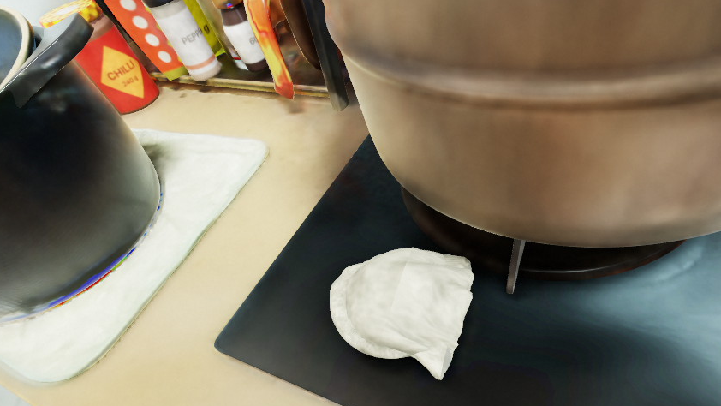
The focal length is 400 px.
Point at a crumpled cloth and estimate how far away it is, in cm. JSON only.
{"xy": [410, 289], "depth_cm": 22.2}
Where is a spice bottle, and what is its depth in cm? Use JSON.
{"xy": [199, 56], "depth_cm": 47.4}
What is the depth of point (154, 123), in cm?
49.3
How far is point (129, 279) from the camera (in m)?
0.329
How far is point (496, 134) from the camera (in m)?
0.142
